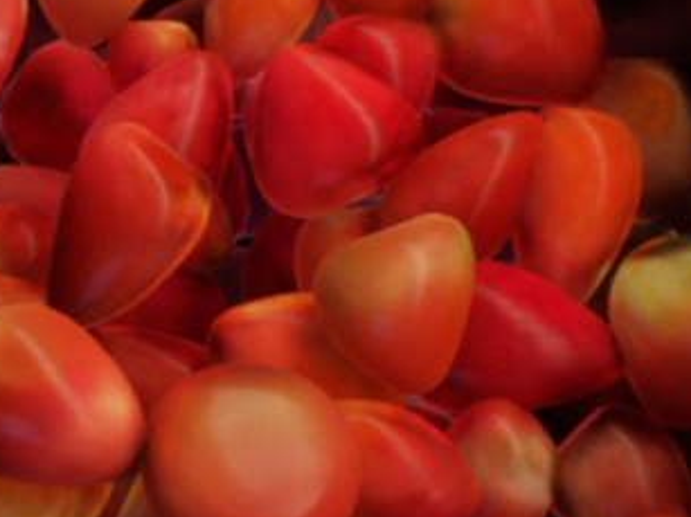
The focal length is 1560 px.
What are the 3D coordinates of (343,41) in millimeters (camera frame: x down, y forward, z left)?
(-34, 249, 1)

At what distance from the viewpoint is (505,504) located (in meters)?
0.223

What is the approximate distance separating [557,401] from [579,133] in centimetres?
4.0

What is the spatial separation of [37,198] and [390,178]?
0.252 ft

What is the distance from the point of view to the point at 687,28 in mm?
273

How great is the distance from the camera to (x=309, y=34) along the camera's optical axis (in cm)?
31.1

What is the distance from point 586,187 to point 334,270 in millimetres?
42

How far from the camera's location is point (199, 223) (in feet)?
0.708

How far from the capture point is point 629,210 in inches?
9.33

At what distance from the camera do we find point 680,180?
0.855 ft

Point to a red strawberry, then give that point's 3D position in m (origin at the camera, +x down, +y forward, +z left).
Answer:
(255, 473), at (0.026, 0.188, 0.011)

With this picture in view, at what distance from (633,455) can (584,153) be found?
0.146 feet

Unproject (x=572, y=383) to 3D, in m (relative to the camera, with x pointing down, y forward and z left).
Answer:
(0.018, 0.230, -0.033)

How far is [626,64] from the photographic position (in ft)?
0.851

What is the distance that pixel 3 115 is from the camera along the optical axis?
29.7 centimetres
